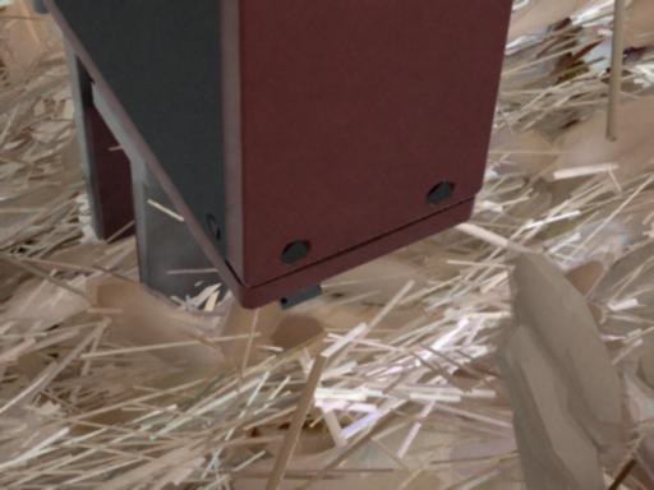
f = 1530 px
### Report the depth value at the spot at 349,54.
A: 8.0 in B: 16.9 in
A

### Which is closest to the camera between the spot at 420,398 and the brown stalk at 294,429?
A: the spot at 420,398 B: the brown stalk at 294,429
B

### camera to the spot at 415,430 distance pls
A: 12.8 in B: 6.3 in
A

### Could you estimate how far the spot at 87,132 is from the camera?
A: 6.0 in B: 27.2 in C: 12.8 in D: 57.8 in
C

